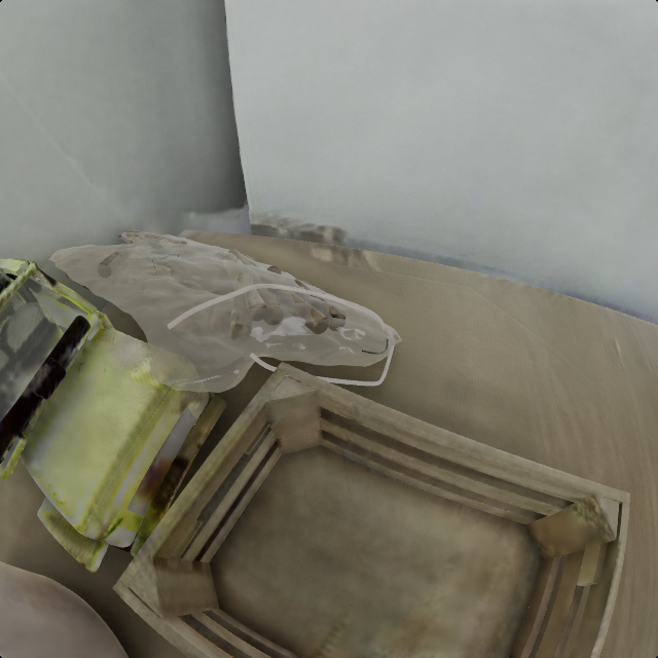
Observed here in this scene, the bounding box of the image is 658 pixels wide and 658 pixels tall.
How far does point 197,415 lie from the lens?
0.460ft

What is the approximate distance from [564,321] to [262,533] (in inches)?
11.05

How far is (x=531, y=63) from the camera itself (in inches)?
7.14

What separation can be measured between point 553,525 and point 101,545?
18.9cm

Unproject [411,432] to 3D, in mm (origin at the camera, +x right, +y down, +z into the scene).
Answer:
(29, 37, 107)

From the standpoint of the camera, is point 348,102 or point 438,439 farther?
point 348,102

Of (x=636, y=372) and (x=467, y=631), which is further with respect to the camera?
(x=636, y=372)

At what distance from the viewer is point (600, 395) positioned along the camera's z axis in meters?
0.175

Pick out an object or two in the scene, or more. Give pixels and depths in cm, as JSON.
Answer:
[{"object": "light wooden crate", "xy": [439, 575], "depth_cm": 10.9}, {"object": "translucent bag", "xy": [209, 309], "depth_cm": 14.7}]

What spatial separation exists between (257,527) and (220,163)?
0.462 meters

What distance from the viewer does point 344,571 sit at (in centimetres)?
11.4

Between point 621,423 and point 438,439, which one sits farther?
point 621,423

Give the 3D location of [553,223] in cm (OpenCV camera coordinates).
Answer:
(25.7, -12.1, 29.0)

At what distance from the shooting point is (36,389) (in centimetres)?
9.0

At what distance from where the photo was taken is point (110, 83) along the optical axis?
19.0cm

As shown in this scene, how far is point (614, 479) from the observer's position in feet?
0.428

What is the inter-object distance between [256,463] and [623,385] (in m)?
0.277

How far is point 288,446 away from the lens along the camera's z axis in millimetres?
150
